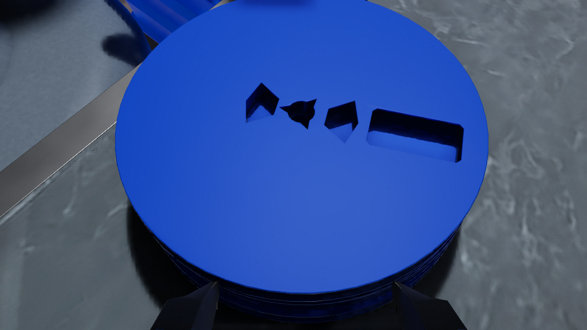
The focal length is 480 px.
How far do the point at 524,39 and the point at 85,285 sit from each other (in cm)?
31.0

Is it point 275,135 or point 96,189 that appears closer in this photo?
point 275,135

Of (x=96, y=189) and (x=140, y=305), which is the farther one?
(x=96, y=189)

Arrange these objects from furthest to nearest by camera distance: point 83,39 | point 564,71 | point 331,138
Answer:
point 83,39 > point 564,71 > point 331,138

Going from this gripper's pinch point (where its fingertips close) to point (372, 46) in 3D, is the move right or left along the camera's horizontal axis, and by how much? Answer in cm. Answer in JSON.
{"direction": "right", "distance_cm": 3.7}

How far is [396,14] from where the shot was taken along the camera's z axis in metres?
0.27

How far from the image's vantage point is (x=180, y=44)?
0.834ft

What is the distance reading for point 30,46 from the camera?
1.779 ft

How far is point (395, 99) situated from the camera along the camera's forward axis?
0.23m

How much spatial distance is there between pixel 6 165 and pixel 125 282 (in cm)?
30.4

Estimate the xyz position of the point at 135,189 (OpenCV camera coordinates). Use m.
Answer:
(-0.069, 0.011, 0.208)

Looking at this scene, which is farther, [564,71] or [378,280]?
[564,71]

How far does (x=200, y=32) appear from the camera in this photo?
0.850 ft

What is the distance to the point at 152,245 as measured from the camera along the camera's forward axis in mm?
246

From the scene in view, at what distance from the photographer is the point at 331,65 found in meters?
0.25

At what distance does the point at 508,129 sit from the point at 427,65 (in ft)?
0.25

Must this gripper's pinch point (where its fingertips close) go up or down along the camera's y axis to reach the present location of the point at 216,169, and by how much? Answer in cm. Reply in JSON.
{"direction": "up", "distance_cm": 4.7}

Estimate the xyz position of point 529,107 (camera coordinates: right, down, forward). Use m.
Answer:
(0.145, -0.035, 0.292)

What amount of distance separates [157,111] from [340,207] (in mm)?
100

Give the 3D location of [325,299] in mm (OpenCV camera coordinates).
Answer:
(13, 55, 193)

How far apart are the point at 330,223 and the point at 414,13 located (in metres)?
0.20

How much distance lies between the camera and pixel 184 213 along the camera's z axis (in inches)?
7.95

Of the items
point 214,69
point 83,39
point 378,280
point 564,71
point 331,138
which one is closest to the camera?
point 378,280

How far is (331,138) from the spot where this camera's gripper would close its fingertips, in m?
0.07

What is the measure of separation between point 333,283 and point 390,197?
46 mm

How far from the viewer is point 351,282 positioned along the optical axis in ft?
0.61

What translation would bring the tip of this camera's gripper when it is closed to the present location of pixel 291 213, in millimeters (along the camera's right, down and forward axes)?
(-6, -29, 2)
